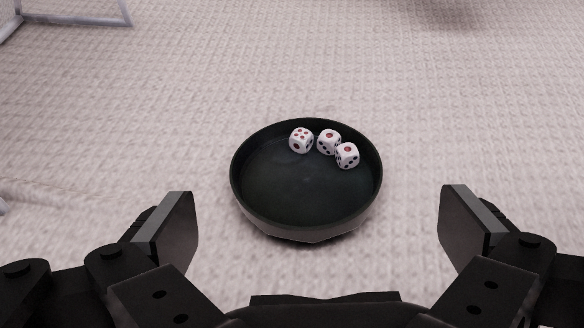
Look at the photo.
Straight-line range from the fingertips to the white die at pixel (301,139): 9.3 centimeters.
To face pixel (86,219) head-on, the hand should translate 12.2 centimeters left and 3.8 centimeters down.
Pixel (86,219) lies ahead of the gripper tips, along the gripper axis, by 6.7 centimeters.
To be level with pixel (478,164), the gripper must still advance 9.8 centimeters.
Relative to my fingers, pixel (63,146) is on my left.
The distance between the lens and pixel (63,146) is 26.1 centimeters.
The side-to-side move that centers the gripper on pixel (478,164) is 9.9 centimeters right.
